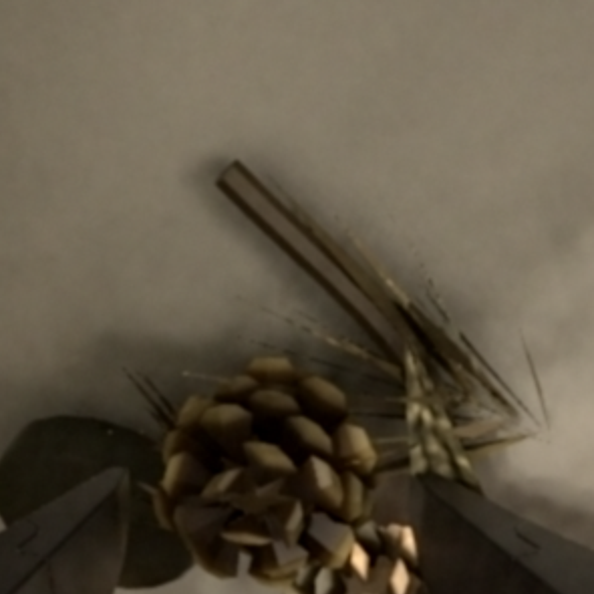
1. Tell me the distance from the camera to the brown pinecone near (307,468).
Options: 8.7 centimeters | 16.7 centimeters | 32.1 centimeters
16.7 centimeters
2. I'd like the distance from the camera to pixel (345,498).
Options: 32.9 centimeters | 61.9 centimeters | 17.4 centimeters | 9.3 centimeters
17.4 centimeters
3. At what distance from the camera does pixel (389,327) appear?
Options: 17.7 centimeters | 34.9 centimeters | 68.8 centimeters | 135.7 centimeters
17.7 centimeters
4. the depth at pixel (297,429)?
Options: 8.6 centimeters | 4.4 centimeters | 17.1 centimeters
17.1 centimeters
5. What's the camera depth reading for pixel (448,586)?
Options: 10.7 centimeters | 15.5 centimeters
15.5 centimeters
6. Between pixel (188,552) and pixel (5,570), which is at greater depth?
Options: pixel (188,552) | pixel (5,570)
pixel (188,552)
